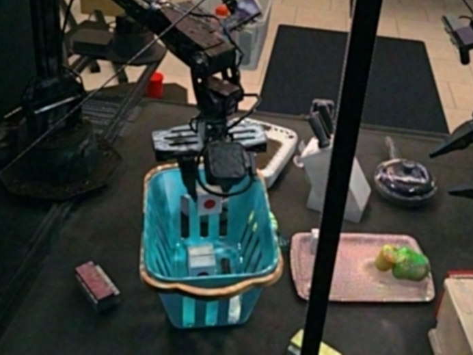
Q: How long is the block seen at column 87, row 282 from one end to the other (centimetres)? Answer in JSON.
A: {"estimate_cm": 7.7}
Q: How long is the lidded pan seen at column 404, row 185 please (centimetres)? Answer in JSON.
A: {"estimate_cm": 11.4}
Q: To pick up the block seen at column 87, row 282, how wide is it across (centimetres)? Answer in JSON.
A: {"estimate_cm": 3.9}
Q: Tell which is farther away: the lidded pan seen at column 404, row 185 or the block seen at column 87, row 282. Answer in JSON.
A: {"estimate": "lidded pan"}
